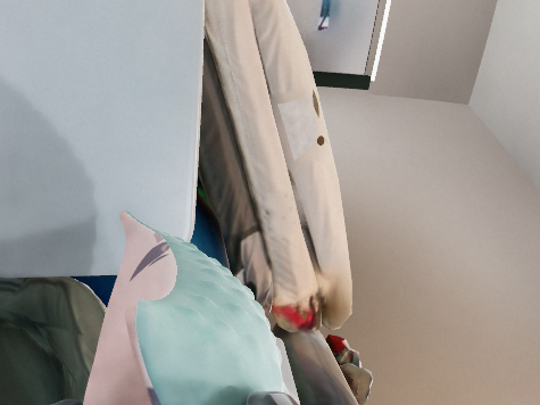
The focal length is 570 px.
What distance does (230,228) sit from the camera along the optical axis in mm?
1061

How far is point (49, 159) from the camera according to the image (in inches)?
15.14

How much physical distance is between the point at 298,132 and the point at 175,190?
2.088 feet

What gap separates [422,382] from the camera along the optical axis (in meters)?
1.887

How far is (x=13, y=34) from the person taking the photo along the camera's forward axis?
0.345 meters

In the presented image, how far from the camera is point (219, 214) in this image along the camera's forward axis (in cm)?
105.8

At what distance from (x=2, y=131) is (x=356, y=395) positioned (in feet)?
2.862

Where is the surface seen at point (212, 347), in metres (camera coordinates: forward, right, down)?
(0.167, -0.017, 0.044)

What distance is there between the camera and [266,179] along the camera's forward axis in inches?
40.94

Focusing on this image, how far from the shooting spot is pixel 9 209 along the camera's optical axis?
38.1 centimetres

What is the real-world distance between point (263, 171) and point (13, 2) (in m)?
0.718

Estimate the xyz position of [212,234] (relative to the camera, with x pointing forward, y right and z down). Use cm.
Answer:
(99.0, -10.1, 5.7)

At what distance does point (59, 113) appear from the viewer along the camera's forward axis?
37.8 cm

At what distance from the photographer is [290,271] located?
1098mm

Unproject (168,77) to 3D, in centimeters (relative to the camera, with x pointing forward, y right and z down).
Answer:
(40.8, -7.2, -9.2)
